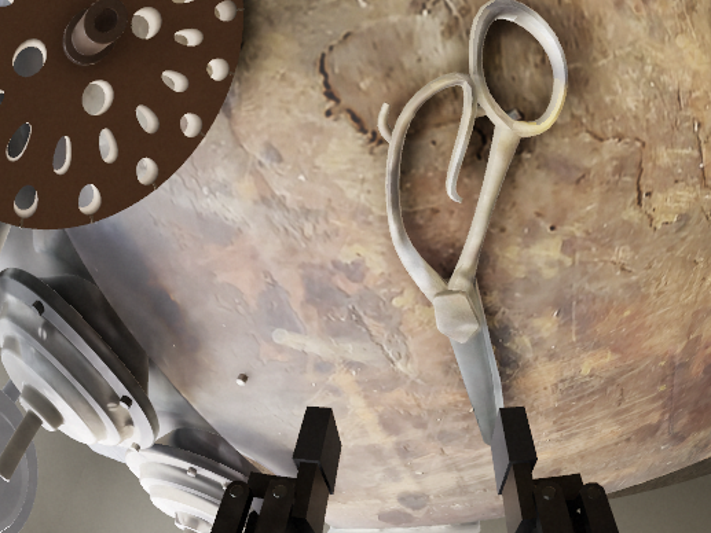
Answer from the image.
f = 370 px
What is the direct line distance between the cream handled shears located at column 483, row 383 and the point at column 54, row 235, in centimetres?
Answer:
approx. 36.8 cm
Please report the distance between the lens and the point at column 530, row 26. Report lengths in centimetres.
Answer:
approx. 10.6 cm
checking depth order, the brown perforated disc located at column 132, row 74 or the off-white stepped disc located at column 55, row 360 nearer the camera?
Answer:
the brown perforated disc
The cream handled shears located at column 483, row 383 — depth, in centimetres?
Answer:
approx. 20.4 cm
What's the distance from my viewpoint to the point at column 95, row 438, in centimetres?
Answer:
approx. 23.8 cm
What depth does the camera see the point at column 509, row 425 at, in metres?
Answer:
approx. 0.078 m
